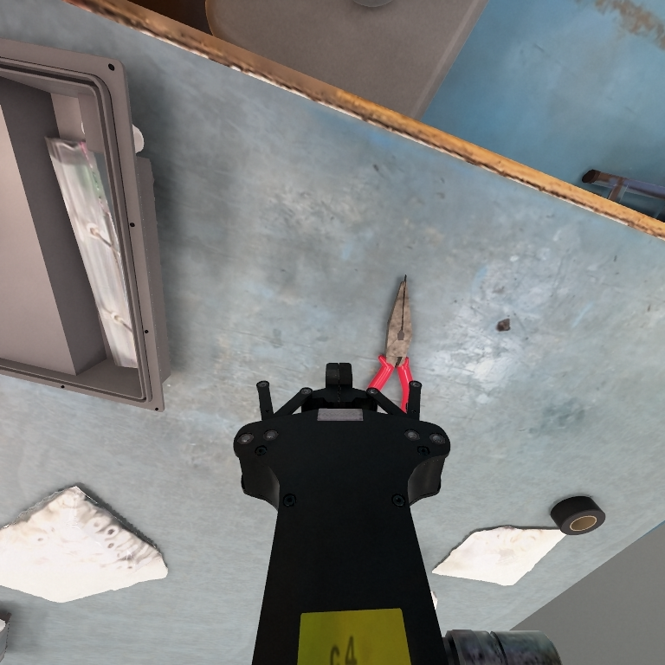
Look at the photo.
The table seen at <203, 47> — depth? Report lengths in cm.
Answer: 16.5 cm
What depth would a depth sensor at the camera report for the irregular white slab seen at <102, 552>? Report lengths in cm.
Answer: 34.4 cm
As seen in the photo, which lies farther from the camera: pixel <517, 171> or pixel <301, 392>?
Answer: Pixel <517, 171>
